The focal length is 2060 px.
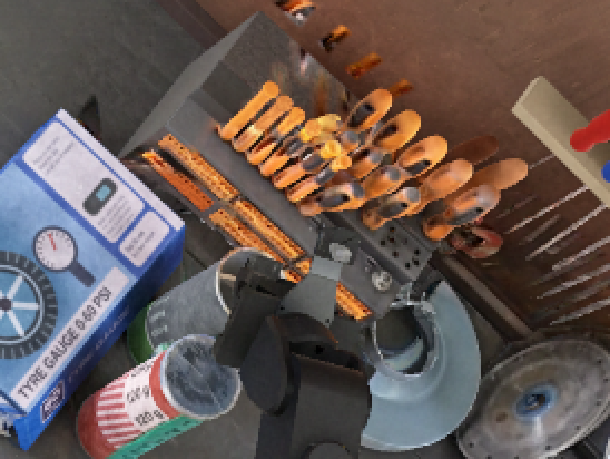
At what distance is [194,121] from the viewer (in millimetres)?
1792

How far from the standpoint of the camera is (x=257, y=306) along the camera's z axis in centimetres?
157.7

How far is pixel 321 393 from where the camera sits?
1.504 meters

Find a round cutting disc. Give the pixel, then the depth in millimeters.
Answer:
(508, 386), 1983 millimeters

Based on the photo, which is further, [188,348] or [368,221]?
[368,221]

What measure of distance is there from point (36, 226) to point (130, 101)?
0.641 feet

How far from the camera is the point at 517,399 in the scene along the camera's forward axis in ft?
6.433

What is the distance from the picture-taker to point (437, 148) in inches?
68.90

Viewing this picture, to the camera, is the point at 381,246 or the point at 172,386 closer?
the point at 172,386

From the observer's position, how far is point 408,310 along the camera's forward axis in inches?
78.95

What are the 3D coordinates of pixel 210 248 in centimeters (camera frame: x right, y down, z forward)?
(-8.8, 1.7, 191.6)

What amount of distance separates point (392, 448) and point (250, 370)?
1.331 feet

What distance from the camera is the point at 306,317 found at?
1.585 metres

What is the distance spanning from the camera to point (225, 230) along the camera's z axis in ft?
6.090

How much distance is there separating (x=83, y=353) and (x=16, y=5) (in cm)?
34.0

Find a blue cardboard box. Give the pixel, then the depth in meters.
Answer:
[12, 339], 1.736 meters

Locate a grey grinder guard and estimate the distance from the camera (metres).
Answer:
(448,386), 1.967 metres

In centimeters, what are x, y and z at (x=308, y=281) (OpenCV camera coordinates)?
(0.3, 4.0, 157.5)

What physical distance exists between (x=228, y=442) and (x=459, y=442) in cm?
23.4

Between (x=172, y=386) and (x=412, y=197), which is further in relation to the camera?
(x=412, y=197)
